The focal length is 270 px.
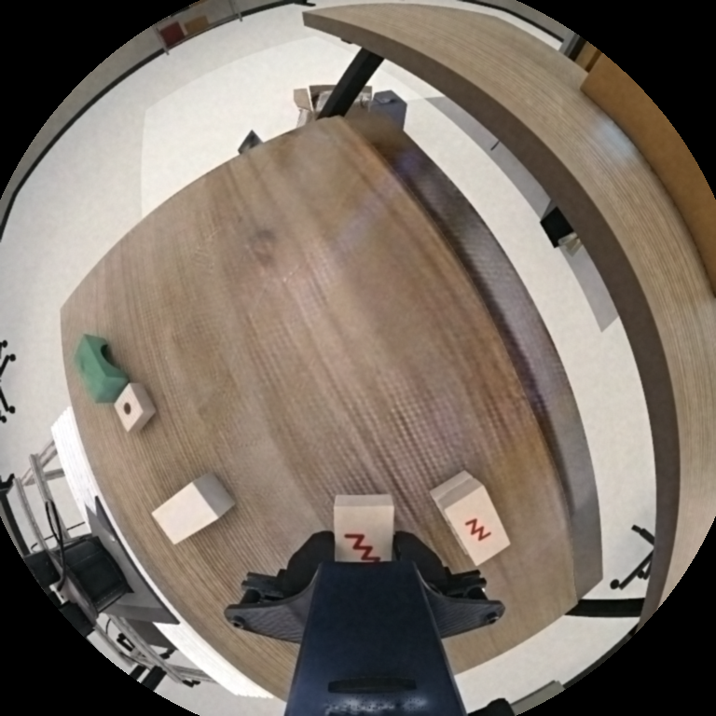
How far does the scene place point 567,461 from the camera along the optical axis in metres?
0.170

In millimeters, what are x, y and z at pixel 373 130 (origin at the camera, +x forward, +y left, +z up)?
(203, -15, 229)

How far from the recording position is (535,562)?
0.519 feet

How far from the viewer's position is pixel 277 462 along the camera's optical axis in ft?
0.564

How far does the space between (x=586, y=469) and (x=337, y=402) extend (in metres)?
0.235

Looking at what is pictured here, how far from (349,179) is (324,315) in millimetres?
123

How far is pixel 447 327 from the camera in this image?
0.589ft

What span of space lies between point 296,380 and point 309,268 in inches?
3.15

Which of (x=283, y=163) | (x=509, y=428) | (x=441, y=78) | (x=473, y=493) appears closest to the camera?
(x=441, y=78)

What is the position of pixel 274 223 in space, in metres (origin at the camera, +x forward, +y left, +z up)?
(0.189, 0.066, 0.107)

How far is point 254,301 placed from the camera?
183 mm

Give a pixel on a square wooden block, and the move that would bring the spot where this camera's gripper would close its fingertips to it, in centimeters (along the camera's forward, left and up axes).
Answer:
(136, 407), offset (3.7, 17.7, 6.4)

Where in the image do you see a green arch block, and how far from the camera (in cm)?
(106,389), 15.5 cm

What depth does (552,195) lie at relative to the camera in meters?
0.065

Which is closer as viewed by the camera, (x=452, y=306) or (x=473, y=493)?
(x=473, y=493)

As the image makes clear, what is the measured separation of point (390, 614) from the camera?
40 millimetres

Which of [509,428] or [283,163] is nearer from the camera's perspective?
[509,428]

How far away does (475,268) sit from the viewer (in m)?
0.187

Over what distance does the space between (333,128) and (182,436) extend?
314 millimetres
